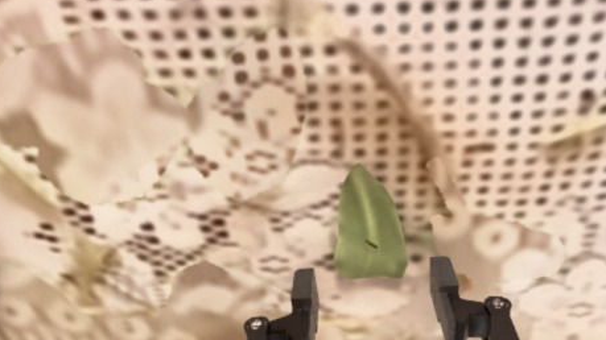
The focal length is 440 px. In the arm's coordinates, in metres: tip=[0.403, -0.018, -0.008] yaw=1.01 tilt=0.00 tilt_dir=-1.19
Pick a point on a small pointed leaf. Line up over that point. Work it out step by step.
Small pointed leaf: pixel (380, 233)
Spot straight below the gripper: (370, 257)
Error right in the image ≈ 0.005 m
Error up in the image ≈ 0.011 m
Image right, in the arm's axes = (cos(yaw), sin(yaw)) = (cos(1.01), sin(1.01)) = (0.532, 0.847)
Image up, in the arm's axes = (-sin(yaw), cos(yaw)) = (-0.847, 0.532)
Move = error right × image right + error up × image up = 0.005 × (0.532, 0.847) + 0.011 × (-0.847, 0.532) = (-0.007, 0.010) m
New position = tip + move = (0.403, -0.018) + (-0.007, 0.010) = (0.396, -0.008) m
Distance to move = √((-0.007)² + 0.010²) = 0.012 m
Already lined up (within 0.02 m)? 0.012 < 0.02, so yes
